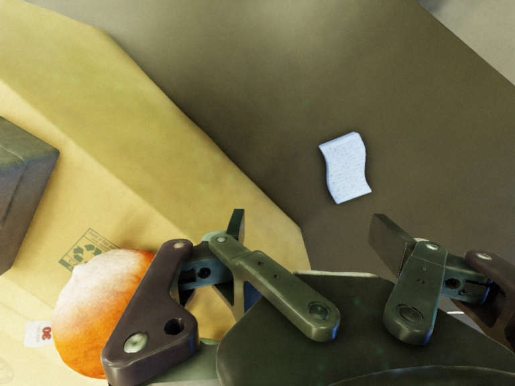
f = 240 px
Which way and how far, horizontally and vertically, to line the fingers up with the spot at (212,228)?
left by 77 mm and down by 36 mm

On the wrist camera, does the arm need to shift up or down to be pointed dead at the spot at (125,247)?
down

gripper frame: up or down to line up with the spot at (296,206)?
down

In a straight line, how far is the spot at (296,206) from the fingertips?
about 296 mm

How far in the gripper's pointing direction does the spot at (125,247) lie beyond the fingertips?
about 10 mm

